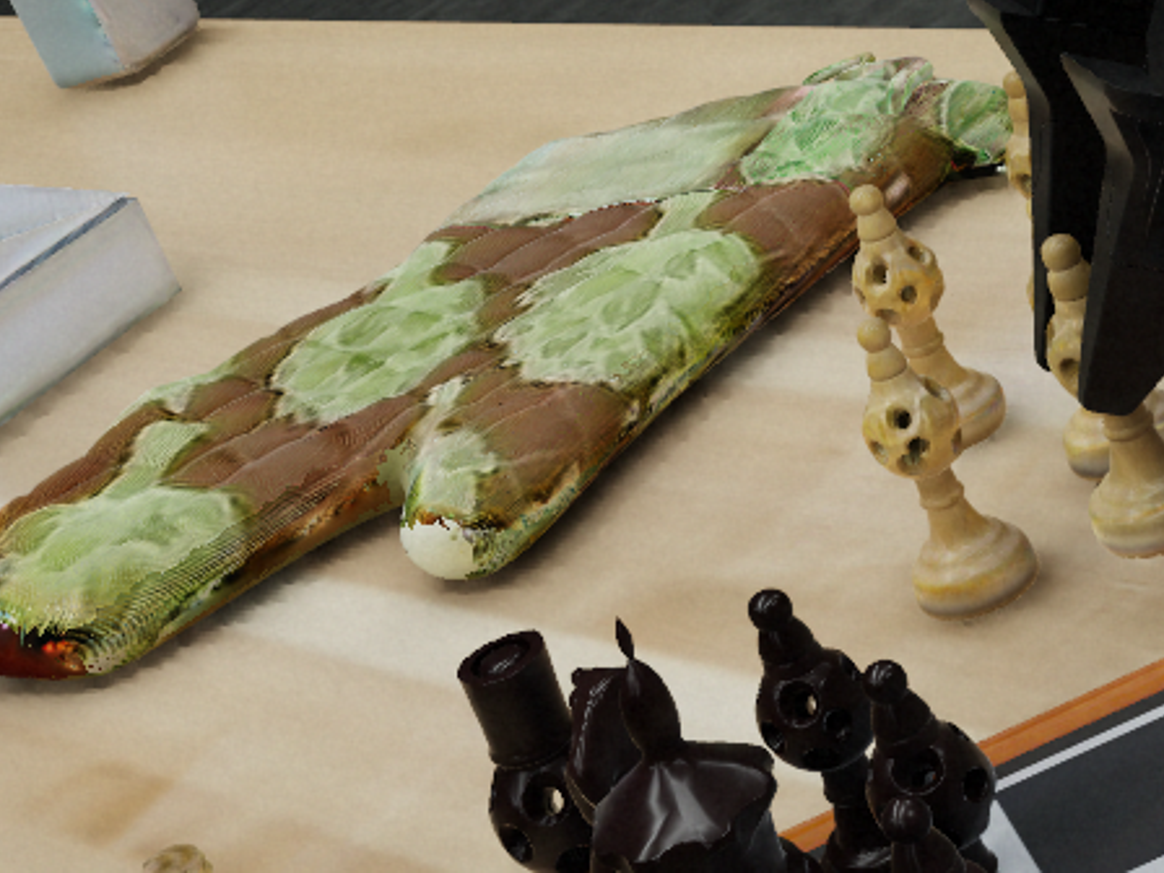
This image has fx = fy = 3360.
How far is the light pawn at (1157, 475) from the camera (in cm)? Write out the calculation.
Real size ≈ 2.5 cm
Endpoints: (1157, 431), (1157, 555)
Size in pixels = 555 - 431 = 124 px
Depth = focal length * real size / size in pixels = 3360 * 2.5 / 124 = 67.7 cm
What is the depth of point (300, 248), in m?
1.118
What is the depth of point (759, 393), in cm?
88.1
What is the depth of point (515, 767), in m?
0.582
